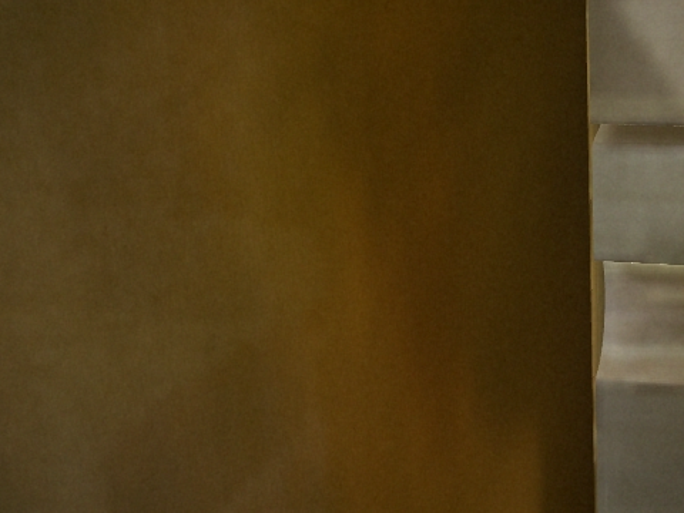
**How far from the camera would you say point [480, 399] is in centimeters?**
60.0cm.

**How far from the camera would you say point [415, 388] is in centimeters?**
51.0cm.

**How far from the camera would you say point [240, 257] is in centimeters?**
36.3cm.

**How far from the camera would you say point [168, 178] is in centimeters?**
32.5cm.

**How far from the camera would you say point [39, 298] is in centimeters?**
27.6cm.

